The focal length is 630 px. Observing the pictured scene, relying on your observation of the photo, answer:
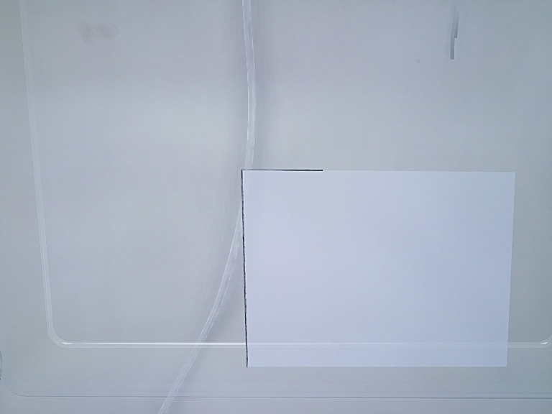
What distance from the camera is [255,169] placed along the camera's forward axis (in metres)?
0.071
